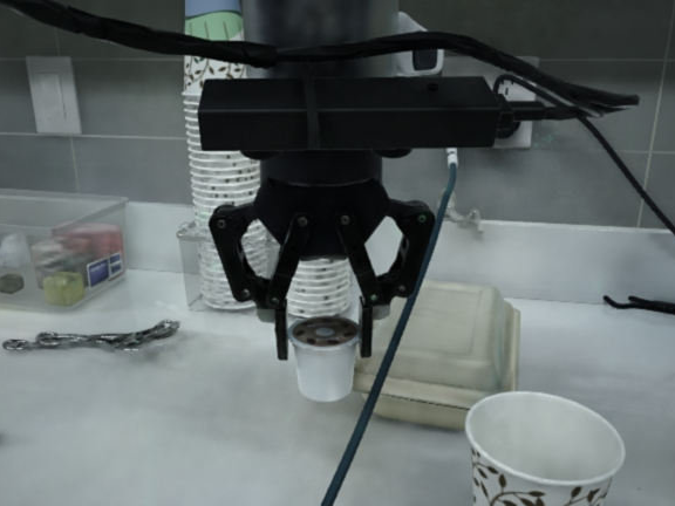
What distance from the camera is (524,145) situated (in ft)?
2.561

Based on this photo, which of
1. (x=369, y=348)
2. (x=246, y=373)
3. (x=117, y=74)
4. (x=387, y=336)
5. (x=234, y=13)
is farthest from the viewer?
(x=117, y=74)

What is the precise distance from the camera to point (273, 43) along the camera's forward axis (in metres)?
0.317

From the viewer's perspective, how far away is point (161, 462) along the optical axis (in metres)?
0.511

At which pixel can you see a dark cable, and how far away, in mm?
(370, 401), 448 mm

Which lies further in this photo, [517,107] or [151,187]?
[151,187]

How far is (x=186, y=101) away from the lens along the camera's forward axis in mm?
727

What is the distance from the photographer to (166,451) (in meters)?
0.525

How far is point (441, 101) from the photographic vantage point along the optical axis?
27.3 centimetres

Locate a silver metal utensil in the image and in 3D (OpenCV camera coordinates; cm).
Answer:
(122,339), at (-24.7, 9.9, 69.9)

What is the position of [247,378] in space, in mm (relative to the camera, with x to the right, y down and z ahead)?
(-94, 131, 637)

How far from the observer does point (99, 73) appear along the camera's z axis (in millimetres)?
873

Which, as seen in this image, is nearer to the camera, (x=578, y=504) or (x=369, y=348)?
(x=578, y=504)

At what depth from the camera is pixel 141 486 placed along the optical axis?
1.585 ft

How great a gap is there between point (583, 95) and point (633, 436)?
16.29 inches

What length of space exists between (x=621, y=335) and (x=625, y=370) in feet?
0.289

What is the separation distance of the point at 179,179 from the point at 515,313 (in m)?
0.514

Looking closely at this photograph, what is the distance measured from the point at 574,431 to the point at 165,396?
388 millimetres

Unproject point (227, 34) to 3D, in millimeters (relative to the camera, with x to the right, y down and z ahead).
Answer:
(-125, -250, 697)

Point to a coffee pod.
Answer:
(320, 347)
